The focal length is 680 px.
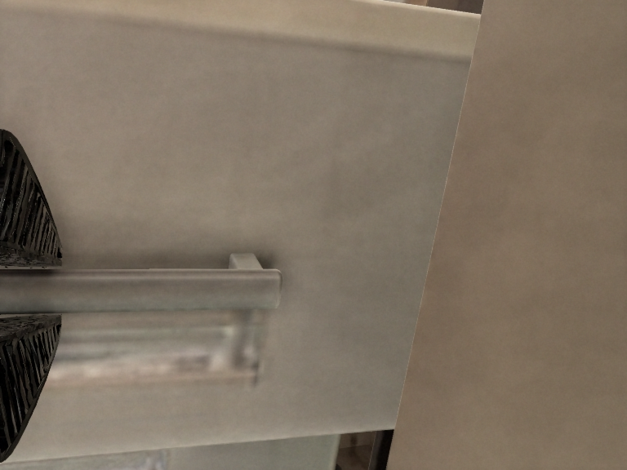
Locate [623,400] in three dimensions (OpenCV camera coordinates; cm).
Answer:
(4.6, 2.5, 10.2)

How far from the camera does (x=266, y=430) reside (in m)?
0.245

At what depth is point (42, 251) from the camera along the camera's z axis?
168 mm

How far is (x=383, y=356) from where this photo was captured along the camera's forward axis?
249 mm

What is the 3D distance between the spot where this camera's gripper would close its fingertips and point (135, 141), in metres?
0.049

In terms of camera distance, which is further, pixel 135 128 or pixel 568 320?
pixel 135 128

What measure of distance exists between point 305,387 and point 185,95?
0.111 m

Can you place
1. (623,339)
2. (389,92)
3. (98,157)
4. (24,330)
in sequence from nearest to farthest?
(623,339) < (24,330) < (98,157) < (389,92)

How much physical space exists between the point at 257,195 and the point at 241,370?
62 millimetres

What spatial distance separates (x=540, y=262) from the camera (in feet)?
0.383

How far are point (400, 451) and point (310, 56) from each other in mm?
114

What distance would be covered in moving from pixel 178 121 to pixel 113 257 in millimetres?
46

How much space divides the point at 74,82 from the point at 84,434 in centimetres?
11.4

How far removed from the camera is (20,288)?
17.7cm

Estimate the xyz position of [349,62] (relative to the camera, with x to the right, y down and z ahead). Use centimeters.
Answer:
(1.1, -5.2, 20.5)

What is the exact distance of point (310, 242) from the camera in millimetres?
223

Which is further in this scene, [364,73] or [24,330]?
[364,73]

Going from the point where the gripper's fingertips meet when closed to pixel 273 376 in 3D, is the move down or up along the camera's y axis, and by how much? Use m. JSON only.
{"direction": "down", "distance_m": 0.034}

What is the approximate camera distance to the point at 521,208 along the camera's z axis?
0.396ft

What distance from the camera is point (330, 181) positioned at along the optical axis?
0.713ft

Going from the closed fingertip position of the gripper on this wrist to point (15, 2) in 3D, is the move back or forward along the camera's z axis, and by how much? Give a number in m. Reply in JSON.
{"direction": "back", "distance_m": 0.020}

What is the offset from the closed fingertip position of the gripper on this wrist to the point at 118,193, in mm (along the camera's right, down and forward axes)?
(19, -28, 5)

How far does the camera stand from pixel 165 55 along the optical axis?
188mm

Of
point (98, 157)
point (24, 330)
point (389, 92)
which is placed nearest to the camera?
point (24, 330)

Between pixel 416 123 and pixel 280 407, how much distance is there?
110mm

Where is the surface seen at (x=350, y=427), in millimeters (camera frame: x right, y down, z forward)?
(14, 72, 256)

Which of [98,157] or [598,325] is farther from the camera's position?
[98,157]
